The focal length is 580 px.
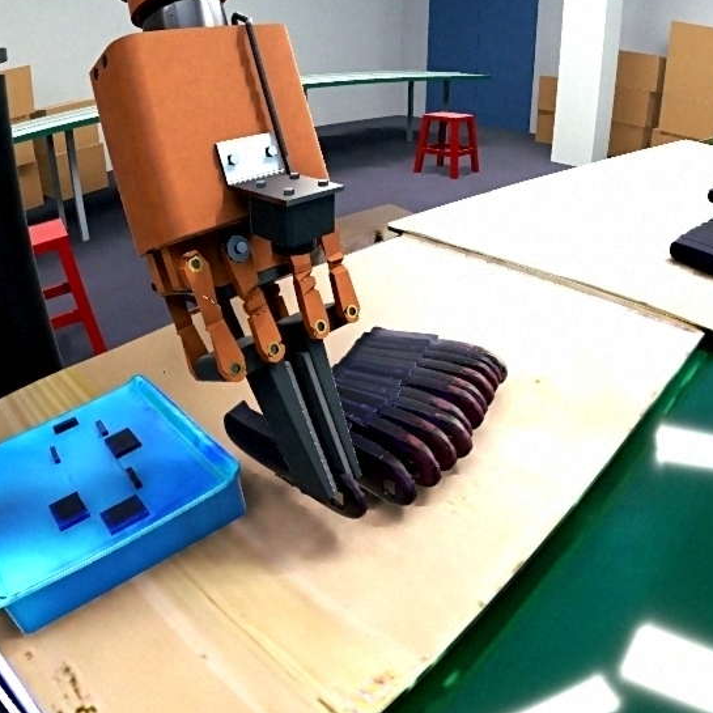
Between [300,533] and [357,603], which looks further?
[300,533]

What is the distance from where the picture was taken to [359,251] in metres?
0.615

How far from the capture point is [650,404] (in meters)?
0.353

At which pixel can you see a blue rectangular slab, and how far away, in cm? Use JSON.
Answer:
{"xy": [115, 470], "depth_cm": 28.7}

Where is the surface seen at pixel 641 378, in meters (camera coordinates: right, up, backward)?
(0.206, -0.016, -0.381)

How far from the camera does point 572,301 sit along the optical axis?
496 mm

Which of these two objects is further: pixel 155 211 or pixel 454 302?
pixel 454 302

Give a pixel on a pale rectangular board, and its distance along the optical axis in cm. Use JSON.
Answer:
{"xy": [626, 237], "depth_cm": 64.2}

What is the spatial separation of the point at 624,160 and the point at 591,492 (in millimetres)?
1067

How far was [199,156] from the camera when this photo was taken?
200 millimetres

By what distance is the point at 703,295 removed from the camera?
1.623ft

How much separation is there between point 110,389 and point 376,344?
19.6 cm

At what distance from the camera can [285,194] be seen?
0.191 meters

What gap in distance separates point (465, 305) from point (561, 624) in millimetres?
311

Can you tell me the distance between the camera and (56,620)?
227 millimetres

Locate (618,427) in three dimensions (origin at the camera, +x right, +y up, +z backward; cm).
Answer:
(16.4, -4.5, -33.5)

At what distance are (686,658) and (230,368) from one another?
232 millimetres

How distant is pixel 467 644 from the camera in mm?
226

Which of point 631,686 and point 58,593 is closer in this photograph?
point 631,686
